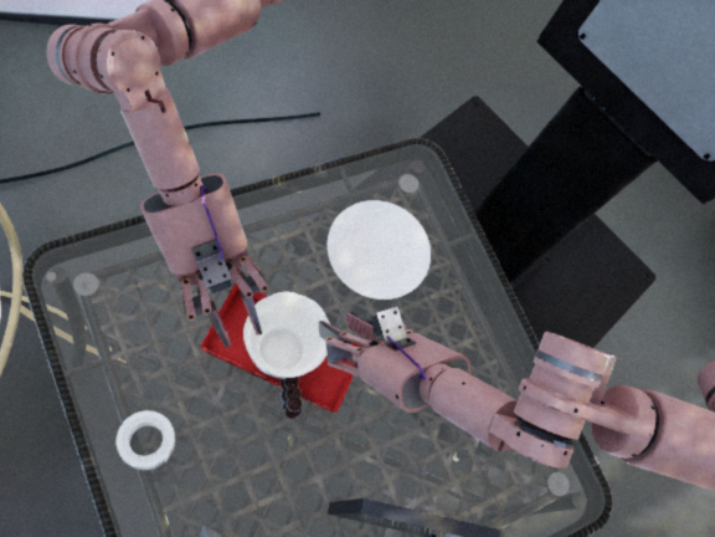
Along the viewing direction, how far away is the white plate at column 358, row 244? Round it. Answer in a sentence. In this image, the depth of the white plate at column 358, row 244 is roughly 105cm.
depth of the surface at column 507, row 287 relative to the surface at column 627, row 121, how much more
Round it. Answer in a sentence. Relative to the surface at column 627, row 121, the surface at column 507, row 287 is further back by 20cm.
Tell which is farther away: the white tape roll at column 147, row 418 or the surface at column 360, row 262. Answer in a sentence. Measured from the camera, the farther of the white tape roll at column 147, row 418 and the surface at column 360, row 262 is the surface at column 360, row 262.
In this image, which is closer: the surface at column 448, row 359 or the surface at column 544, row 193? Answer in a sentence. Between the surface at column 448, row 359 and the surface at column 544, row 193, the lens is nearest to the surface at column 448, row 359.
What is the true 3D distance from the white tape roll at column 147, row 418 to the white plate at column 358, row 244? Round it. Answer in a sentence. The white tape roll at column 147, row 418 and the white plate at column 358, row 244 sit about 38cm from each other.
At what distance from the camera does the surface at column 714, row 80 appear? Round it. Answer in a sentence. Seen from the camera, the surface at column 714, row 80 lies at a depth of 76cm.
